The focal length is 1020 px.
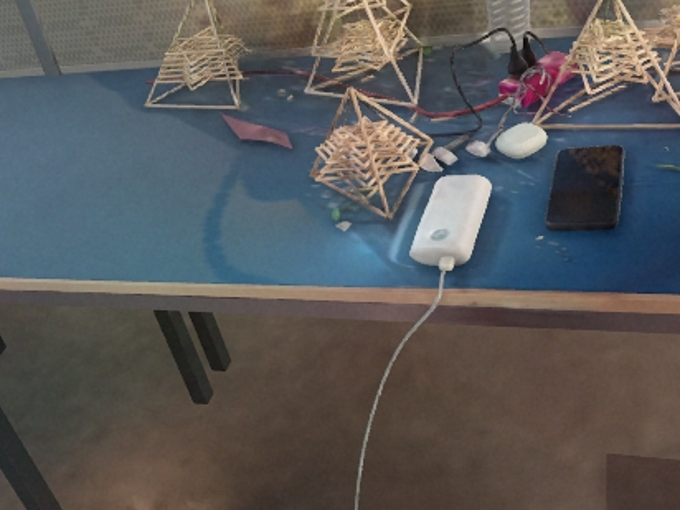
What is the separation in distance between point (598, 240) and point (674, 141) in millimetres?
212

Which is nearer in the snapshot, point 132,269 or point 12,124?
point 132,269

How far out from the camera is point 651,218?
1171mm

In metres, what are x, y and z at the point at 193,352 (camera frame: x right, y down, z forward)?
(-0.329, 0.219, 2.287)

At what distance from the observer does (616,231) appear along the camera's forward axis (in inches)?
45.91

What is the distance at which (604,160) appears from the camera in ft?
4.151

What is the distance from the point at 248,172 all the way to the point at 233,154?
6.6cm

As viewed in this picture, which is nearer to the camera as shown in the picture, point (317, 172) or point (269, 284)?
point (269, 284)

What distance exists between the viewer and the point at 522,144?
131.0 cm

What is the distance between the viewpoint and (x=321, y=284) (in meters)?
1.210

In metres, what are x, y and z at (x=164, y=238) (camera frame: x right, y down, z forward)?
(-0.236, -0.022, 1.368)

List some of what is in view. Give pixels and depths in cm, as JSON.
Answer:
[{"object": "white power bank", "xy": [443, 228], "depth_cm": 118.8}, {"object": "black phone", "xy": [586, 177], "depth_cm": 124.5}]

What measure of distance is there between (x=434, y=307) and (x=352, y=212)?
0.712ft

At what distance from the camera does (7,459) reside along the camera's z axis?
1.714 metres

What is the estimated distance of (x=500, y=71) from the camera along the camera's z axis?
152.3 cm

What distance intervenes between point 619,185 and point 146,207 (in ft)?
2.117

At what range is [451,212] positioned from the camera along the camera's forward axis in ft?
3.975
